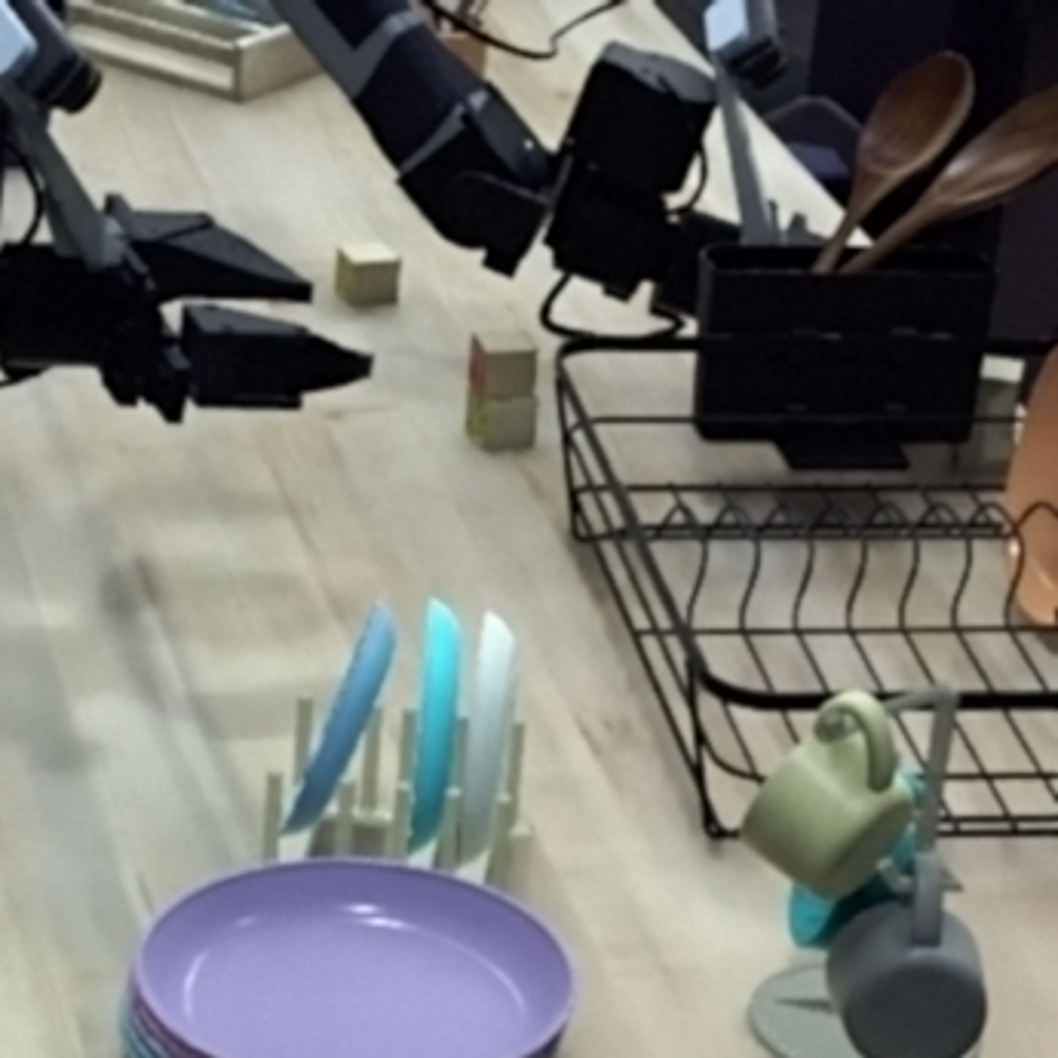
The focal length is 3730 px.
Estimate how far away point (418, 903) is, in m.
1.54
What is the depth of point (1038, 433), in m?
1.93
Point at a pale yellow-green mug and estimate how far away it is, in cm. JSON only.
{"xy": [820, 789], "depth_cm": 143.9}
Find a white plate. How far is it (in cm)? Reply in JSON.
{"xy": [501, 703], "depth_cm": 155.9}
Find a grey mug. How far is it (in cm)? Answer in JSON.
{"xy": [915, 973], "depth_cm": 145.3}
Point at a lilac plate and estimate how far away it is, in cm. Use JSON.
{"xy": [338, 976], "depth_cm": 149.9}
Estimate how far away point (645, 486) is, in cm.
195.5
